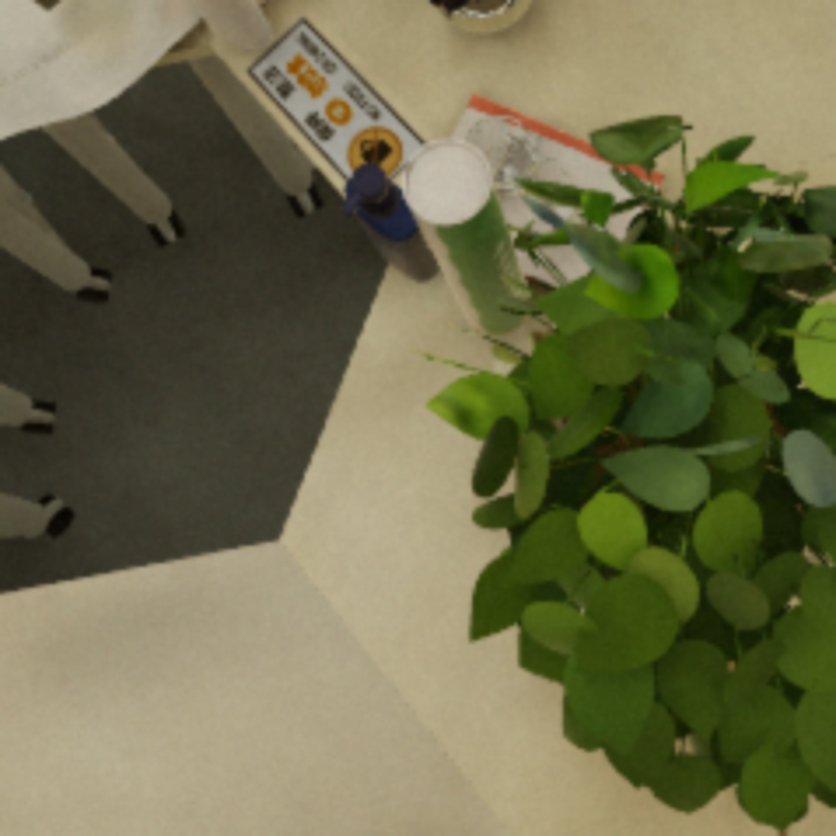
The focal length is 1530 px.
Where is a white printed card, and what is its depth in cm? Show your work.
Position in the image: (313, 96)
Endpoints: (308, 140), (377, 75)
Apparent size = √((377 - 308)² + (140 - 75)²) = 95 px
Actual size ≈ 9.9 cm
Distance from the camera = focal length · actual size / apparent size = 1530 · 9.9 / 95 = 159.4 cm
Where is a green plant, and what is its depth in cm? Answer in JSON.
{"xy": [648, 414], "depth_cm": 112.9}
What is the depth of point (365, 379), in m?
1.50
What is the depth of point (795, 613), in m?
1.11
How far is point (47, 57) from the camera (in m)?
1.62
